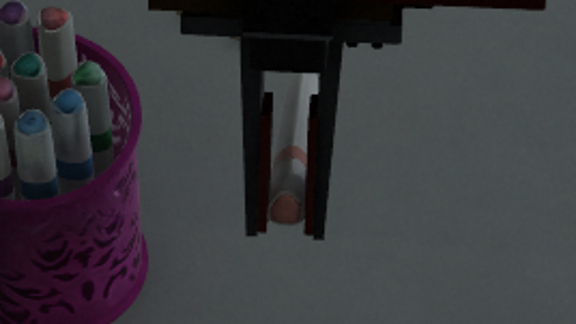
the point at (261, 80) distance to camera = 884 millimetres.
the point at (48, 13) to the magenta marker holder at (24, 290) dist = 113 millimetres.
depth of the point at (93, 275) = 1062 millimetres.
the point at (41, 20) observed depth = 1016 millimetres.
the magenta marker holder at (24, 290) depth (from camera) = 1059 millimetres.
